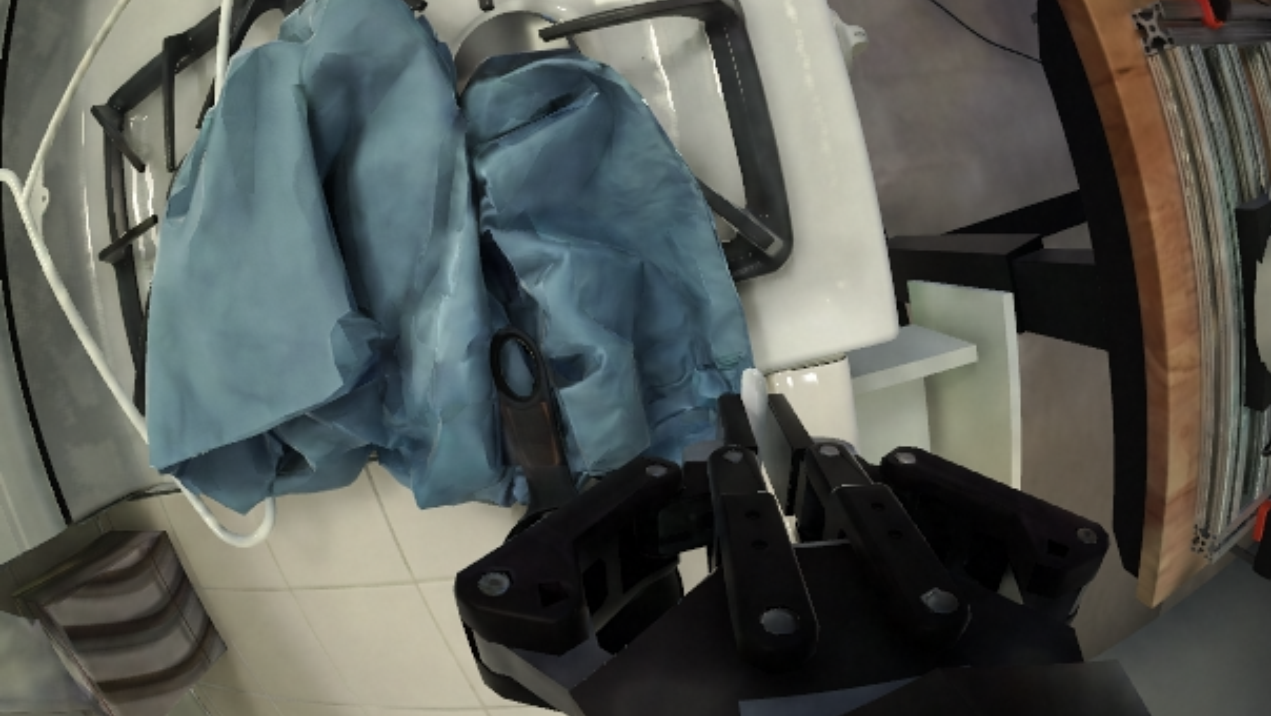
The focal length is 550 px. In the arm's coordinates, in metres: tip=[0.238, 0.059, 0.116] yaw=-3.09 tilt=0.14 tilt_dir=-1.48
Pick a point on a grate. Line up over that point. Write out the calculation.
Grate: at (156, 72)
Going straight down, the gripper lands at: (722, 368)
Gap right in the image: about -0.386 m
Gap up in the image: about 0.201 m
Image right, in the arm's axes = (cos(yaw), sin(yaw)) = (cos(-3.09), sin(-3.09)) = (-0.999, -0.052)
Image up, in the arm's axes = (-sin(yaw), cos(yaw)) = (0.052, -0.999)
Move = gap right * image right + gap up * image up = -0.386 * (-0.999, -0.052) + 0.201 * (0.052, -0.999) = (0.396, -0.181) m
New position = tip + move = (0.238, 0.059) + (0.396, -0.181) = (0.634, -0.122) m
Length of the move = sqrt(0.396^2 + (-0.181)^2) = 0.435 m
Already lined up (within 0.02 m)? 0.435 >= 0.02, so no
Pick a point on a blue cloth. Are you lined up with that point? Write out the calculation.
Blue cloth: at (331, 346)
Going straight down, the gripper lands at: (722, 368)
Gap right in the image: about -0.151 m
Gap up in the image: about 0.022 m
Image right, in the arm's axes = (cos(yaw), sin(yaw)) = (cos(-3.09), sin(-3.09)) = (-0.999, -0.052)
Image up, in the arm's axes = (-sin(yaw), cos(yaw)) = (0.052, -0.999)
Move = gap right * image right + gap up * image up = -0.151 * (-0.999, -0.052) + 0.022 * (0.052, -0.999) = (0.152, -0.014) m
New position = tip + move = (0.238, 0.059) + (0.152, -0.014) = (0.390, 0.045) m
Length of the move = sqrt(0.152^2 + (-0.014)^2) = 0.153 m
Lined up (within 0.02 m)? 0.153 >= 0.02, so no
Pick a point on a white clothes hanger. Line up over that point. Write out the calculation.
White clothes hanger: at (118, 394)
Going straight down, the gripper lands at: (722, 368)
Gap right in the image: about -0.311 m
Gap up in the image: about -0.004 m
Image right, in the arm's axes = (cos(yaw), sin(yaw)) = (cos(-3.09), sin(-3.09)) = (-0.999, -0.052)
Image up, in the arm's axes = (-sin(yaw), cos(yaw)) = (0.052, -0.999)
Move = gap right * image right + gap up * image up = -0.311 * (-0.999, -0.052) + (-0.004) * (0.052, -0.999) = (0.310, 0.020) m
New position = tip + move = (0.238, 0.059) + (0.310, 0.020) = (0.548, 0.079) m
Length of the move = sqrt(0.310^2 + 0.020^2) = 0.311 m
Already lined up (within 0.02 m)? 0.311 >= 0.02, so no
